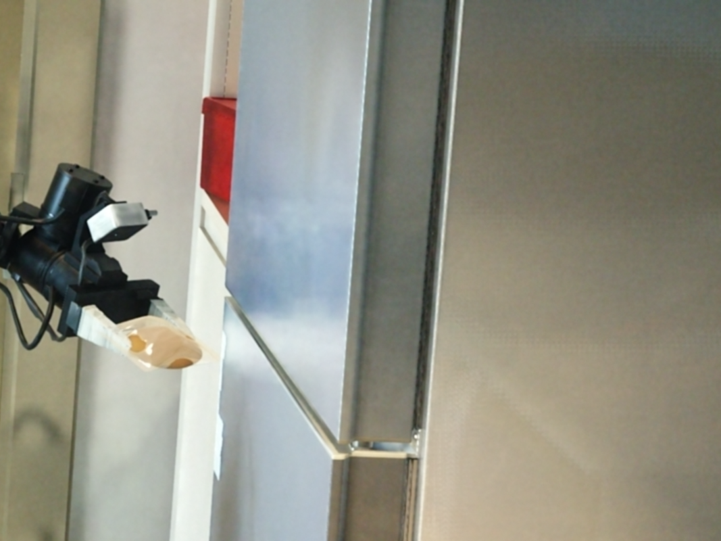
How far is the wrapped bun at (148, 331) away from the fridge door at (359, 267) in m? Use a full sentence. The real-world distance between the wrapped bun at (148, 331) and the fridge door at (359, 267) is approximately 0.74 m.
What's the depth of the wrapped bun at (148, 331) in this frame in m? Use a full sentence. The z-distance from the camera to the wrapped bun at (148, 331) is 3.12 m.
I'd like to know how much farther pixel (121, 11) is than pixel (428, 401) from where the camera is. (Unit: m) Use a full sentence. Behind pixel (428, 401), at a greater camera distance, sits pixel (121, 11), by 1.58 m.
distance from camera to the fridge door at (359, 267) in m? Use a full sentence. The range from the camera to the fridge door at (359, 267) is 2.41 m.
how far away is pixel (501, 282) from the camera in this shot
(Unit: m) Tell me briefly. The picture puts pixel (501, 282) at a depth of 2.43 m.
